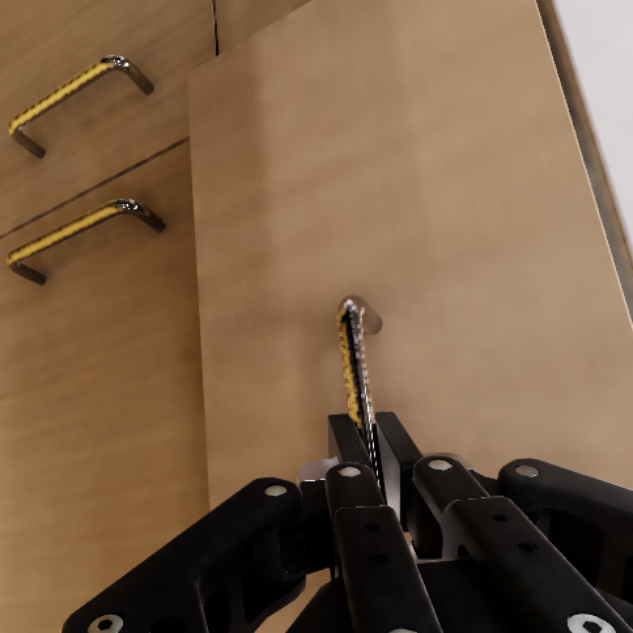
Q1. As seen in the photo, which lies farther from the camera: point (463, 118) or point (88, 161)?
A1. point (88, 161)

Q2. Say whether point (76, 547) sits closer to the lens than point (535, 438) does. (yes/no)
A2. no

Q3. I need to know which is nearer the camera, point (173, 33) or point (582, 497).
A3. point (582, 497)

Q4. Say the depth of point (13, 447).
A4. 313 millimetres

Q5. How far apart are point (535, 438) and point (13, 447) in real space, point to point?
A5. 301 millimetres

